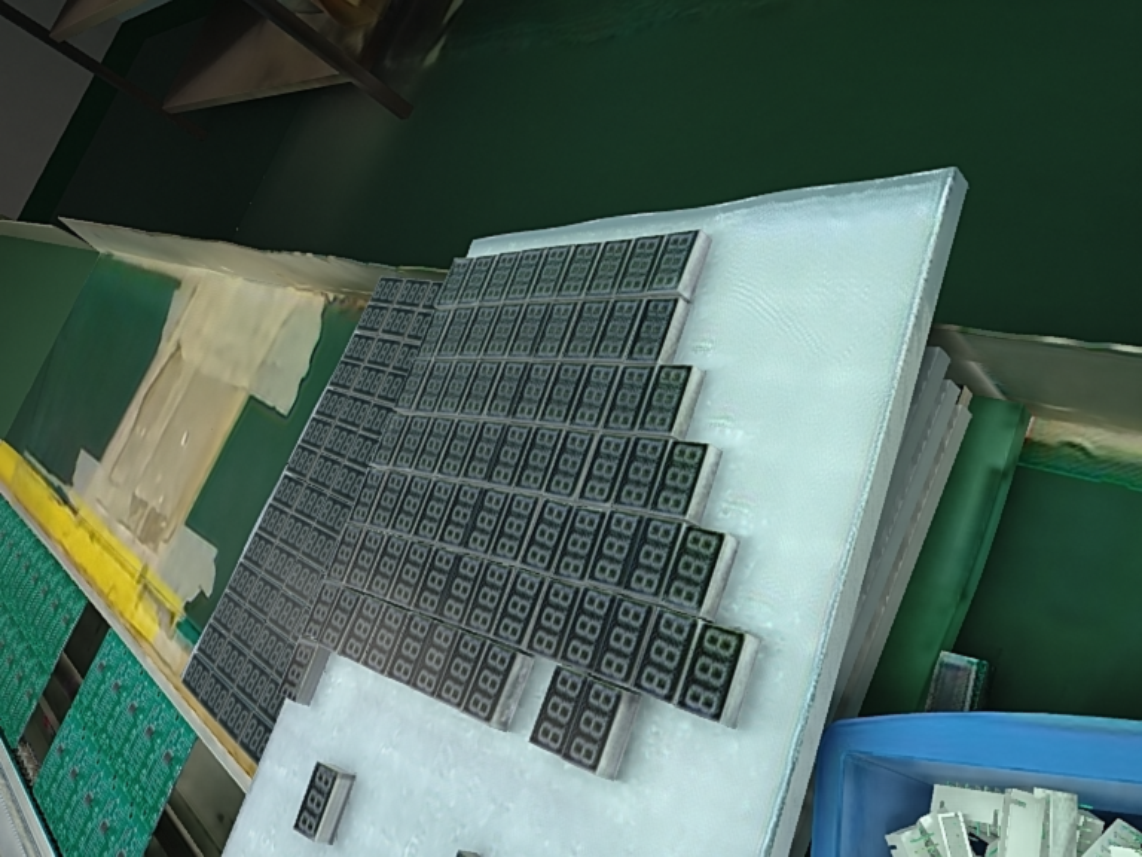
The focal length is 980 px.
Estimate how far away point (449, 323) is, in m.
0.396
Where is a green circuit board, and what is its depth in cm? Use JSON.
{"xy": [103, 783], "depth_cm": 62.9}
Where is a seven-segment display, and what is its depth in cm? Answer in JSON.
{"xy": [362, 624], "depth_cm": 35.3}
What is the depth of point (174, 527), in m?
0.690
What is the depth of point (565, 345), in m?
0.338
